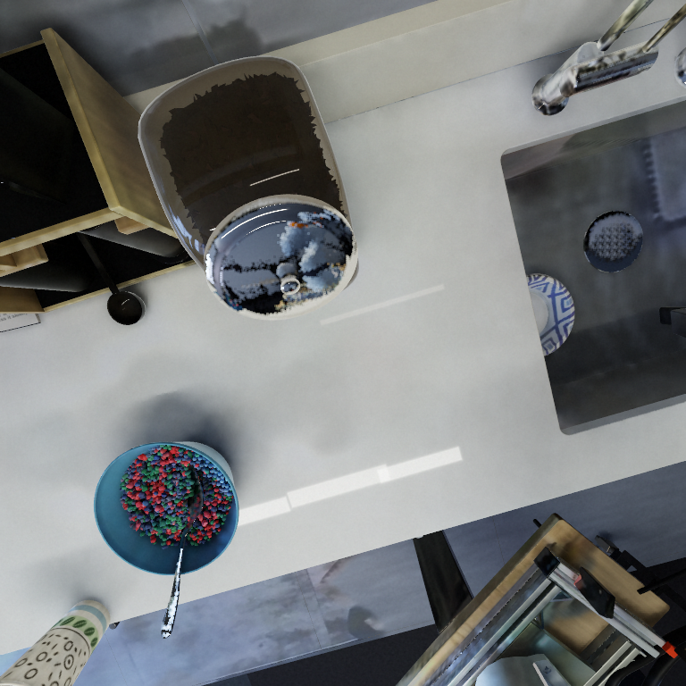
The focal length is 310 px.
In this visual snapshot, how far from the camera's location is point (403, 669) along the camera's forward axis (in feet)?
4.88

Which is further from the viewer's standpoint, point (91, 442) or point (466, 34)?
point (91, 442)

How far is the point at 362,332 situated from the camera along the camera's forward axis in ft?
1.40

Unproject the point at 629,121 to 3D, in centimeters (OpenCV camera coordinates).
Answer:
(41.3, -31.9, 44.6)

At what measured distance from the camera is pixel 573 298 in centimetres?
59.2

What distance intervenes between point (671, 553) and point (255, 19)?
234.9 centimetres

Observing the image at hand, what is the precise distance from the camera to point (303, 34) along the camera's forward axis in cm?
28.2

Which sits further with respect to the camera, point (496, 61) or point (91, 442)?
point (91, 442)

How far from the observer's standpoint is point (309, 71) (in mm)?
302

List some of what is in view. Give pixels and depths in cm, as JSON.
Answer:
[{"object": "glass jar", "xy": [232, 118], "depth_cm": 21.2}, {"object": "metal spoon", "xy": [192, 502], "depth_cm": 41.4}, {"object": "blue bowl", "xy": [146, 556], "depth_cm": 39.9}, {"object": "patterned paper cup", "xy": [84, 619], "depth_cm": 43.7}, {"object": "black coffee scoop", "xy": [123, 301], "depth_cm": 41.0}]

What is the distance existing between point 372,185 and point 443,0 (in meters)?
0.17

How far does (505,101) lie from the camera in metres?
0.40

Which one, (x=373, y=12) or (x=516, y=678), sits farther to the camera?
(x=516, y=678)

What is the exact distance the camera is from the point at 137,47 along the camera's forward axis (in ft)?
0.82

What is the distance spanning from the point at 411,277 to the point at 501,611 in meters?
0.69

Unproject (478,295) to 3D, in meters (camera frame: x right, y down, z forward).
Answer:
(0.185, -0.065, 0.422)

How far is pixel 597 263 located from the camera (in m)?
0.58

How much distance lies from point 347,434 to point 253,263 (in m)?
0.29
